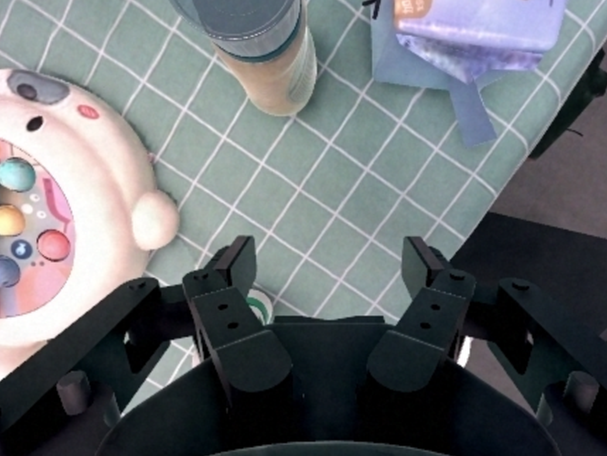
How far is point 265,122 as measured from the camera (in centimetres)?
27.2

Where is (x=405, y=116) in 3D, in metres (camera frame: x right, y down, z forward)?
(0.088, -0.094, 0.259)

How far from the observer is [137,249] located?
27.8 cm

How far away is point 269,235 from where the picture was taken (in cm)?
28.7

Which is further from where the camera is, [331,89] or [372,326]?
[331,89]

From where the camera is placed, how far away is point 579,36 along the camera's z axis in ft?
0.779

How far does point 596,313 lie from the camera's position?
29.1 cm

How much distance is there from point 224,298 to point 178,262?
0.753 ft

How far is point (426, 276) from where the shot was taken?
11.2 centimetres

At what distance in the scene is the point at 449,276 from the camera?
0.104 meters

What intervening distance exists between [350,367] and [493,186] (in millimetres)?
255

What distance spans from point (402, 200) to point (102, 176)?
0.783 feet

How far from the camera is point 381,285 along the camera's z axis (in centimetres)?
28.4

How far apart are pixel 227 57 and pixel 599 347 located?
0.183 m

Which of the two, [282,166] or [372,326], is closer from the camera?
[372,326]

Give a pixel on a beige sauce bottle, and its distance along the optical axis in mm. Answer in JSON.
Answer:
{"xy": [268, 81], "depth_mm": 177}

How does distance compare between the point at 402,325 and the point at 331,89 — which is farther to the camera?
the point at 331,89

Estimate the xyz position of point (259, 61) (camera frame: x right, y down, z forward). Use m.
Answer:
(-0.020, -0.080, 0.156)
